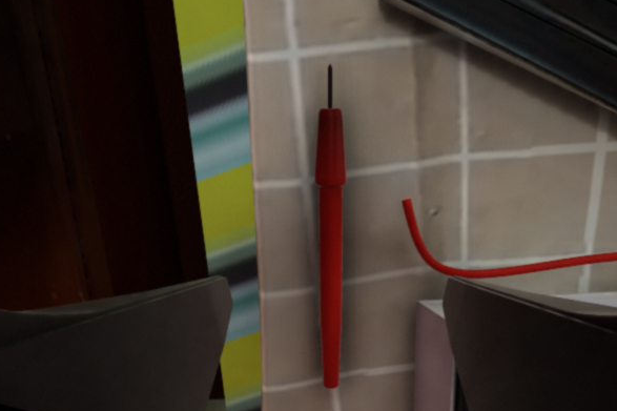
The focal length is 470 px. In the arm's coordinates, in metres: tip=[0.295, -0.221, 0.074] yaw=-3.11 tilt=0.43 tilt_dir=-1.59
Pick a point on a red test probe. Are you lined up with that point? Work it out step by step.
Red test probe: pixel (332, 141)
Spot straight below the gripper: (336, 256)
Gap right in the picture: about -0.001 m
Gap up in the picture: about 0.038 m
Picture right, in the arm's axes = (cos(yaw), sin(yaw)) = (cos(-3.11), sin(-3.11)) = (-1.000, -0.032)
Picture up, in the arm's axes = (-sin(yaw), cos(yaw)) = (0.032, -1.000)
Move = gap right * picture right + gap up * picture up = -0.001 * (-1.000, -0.032) + 0.038 * (0.032, -1.000) = (0.002, -0.038) m
Goal = tip + move = (0.295, -0.221) + (0.002, -0.038) = (0.297, -0.259) m
Length of the move = sqrt(0.002^2 + (-0.038)^2) = 0.038 m
Lined up (within 0.02 m)? 0.038 >= 0.02, so no
